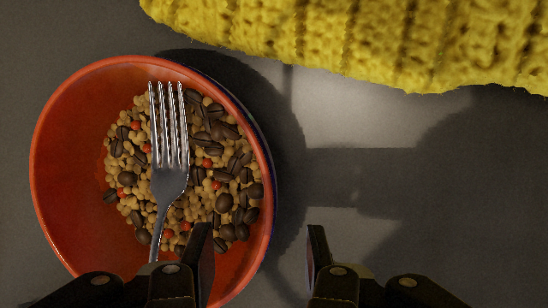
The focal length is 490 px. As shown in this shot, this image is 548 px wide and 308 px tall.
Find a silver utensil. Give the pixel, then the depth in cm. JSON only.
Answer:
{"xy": [165, 182], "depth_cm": 27.6}

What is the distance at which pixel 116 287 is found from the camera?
13.2 centimetres

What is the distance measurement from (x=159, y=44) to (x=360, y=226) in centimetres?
15.7

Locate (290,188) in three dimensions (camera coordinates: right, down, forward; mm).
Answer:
(10, 20, 281)

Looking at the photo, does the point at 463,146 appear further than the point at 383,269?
No

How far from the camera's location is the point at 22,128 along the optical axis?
32.8 centimetres

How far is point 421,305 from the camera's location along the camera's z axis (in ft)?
0.402

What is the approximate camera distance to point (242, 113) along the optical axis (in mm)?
233

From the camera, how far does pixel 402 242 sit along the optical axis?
268 mm

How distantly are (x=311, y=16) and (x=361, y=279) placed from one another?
0.445 feet

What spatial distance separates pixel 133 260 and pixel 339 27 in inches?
7.22

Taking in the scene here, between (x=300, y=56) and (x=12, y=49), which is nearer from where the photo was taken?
(x=300, y=56)

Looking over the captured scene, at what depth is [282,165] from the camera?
0.279 metres

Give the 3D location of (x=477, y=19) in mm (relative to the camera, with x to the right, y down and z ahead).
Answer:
(89, -59, 213)

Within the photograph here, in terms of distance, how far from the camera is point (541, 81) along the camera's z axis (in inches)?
8.29

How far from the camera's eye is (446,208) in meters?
0.257

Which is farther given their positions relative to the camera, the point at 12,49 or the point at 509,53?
the point at 12,49
